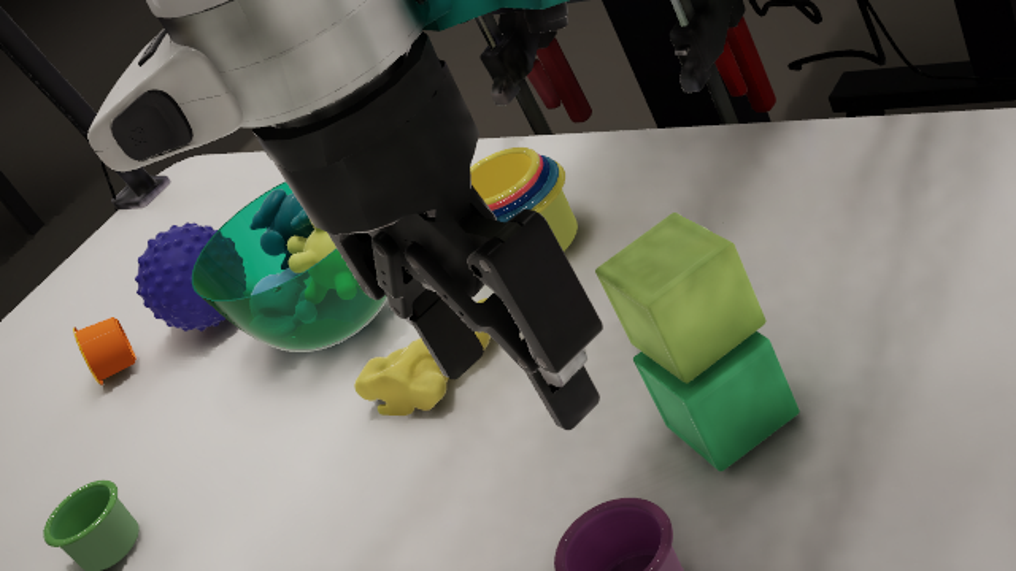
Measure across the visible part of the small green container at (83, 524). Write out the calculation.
True span ≈ 4.6 cm
Edge pixels: (67, 555), (120, 502)
Span in pixels = √((120 − 67)² + (555 − 502)²) = 75 px
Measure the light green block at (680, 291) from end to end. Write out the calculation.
True span ≈ 7.4 cm
Edge pixels: (640, 236), (725, 353)
Span in pixels = √((725 − 640)² + (353 − 236)²) = 145 px
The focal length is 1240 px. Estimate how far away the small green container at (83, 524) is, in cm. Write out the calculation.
Depth = focal length × true span ÷ span in pixels = 1240 × 4.6 ÷ 75 = 76.1 cm
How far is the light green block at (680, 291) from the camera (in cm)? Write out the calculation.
Depth = focal length × true span ÷ span in pixels = 1240 × 7.4 ÷ 145 = 63.3 cm
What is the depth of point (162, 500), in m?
0.844
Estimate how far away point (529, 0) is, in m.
0.449
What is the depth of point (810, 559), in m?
0.575
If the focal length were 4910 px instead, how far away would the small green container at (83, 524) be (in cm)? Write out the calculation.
Depth = focal length × true span ÷ span in pixels = 4910 × 4.6 ÷ 75 = 301.1 cm
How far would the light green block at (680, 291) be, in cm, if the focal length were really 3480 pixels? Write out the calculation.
Depth = focal length × true span ÷ span in pixels = 3480 × 7.4 ÷ 145 = 177.6 cm
